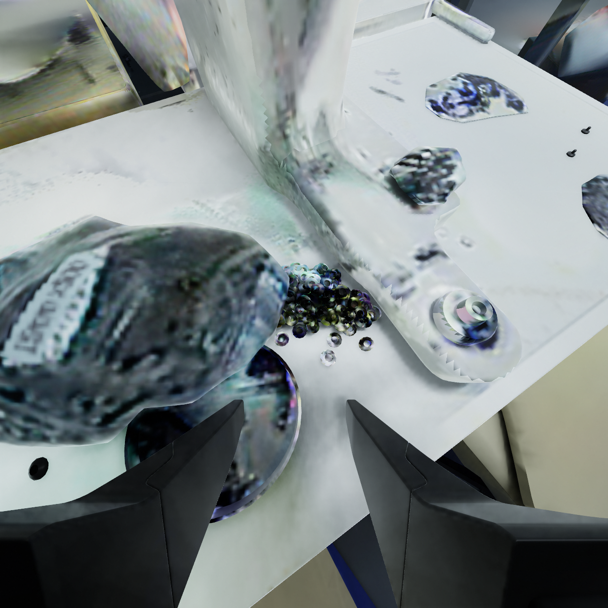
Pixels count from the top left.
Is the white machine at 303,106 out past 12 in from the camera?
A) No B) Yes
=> A
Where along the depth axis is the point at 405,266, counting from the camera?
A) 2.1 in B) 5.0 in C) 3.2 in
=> B
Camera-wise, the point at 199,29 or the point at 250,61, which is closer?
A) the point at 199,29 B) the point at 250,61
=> B
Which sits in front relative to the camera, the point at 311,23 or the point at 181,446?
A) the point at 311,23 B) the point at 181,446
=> B
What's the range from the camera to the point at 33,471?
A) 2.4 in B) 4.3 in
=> B
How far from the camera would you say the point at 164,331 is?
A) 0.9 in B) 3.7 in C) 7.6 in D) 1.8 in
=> B
